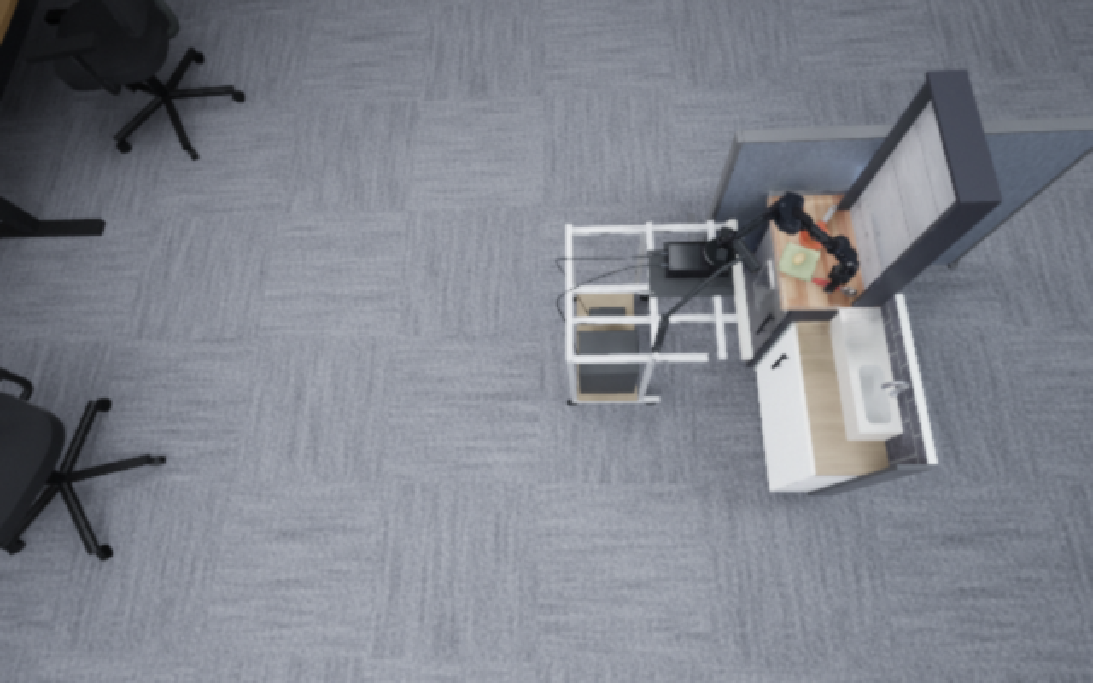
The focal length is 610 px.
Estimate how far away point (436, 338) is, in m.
2.52
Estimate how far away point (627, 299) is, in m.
2.43
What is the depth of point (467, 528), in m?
2.26
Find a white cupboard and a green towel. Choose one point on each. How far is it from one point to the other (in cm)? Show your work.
White cupboard: pixel (779, 427), depth ≈ 206.9 cm
Green towel: pixel (810, 265), depth ≈ 185.1 cm
Difference in the image plane ≈ 52.1 cm
Depth difference = 206.9 − 185.1 = 21.8 cm
Distance = √(difference in the image plane² + depth difference²) = √(52.1² + 21.8²) = 56.5 cm
